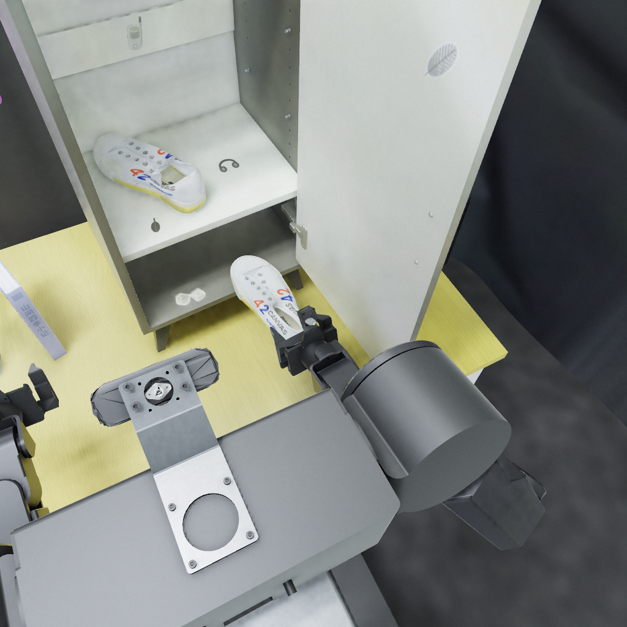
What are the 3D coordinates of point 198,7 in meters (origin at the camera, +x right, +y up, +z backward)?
(-0.206, 0.545, -0.995)

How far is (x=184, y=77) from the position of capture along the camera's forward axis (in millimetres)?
1091

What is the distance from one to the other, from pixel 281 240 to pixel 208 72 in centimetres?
37.3

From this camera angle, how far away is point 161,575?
1.249ft

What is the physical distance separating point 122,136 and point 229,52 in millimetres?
269

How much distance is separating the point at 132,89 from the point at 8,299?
452 millimetres

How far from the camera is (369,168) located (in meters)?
0.792

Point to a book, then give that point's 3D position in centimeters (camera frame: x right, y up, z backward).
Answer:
(10,286), at (-55.5, 5.0, -102.4)

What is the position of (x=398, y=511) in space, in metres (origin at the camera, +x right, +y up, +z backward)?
(0.074, -0.172, -0.486)

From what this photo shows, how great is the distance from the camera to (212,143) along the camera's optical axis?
1125 mm

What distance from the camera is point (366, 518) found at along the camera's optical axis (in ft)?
1.333

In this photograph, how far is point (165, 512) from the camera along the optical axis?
1.324 feet

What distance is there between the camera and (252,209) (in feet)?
3.406

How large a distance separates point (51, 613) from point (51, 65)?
2.894 feet

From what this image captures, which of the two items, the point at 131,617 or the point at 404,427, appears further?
the point at 404,427

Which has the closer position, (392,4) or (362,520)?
(362,520)

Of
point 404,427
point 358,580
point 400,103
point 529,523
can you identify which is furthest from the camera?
point 358,580

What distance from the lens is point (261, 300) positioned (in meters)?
1.080

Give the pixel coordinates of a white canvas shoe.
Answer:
[188, 188]
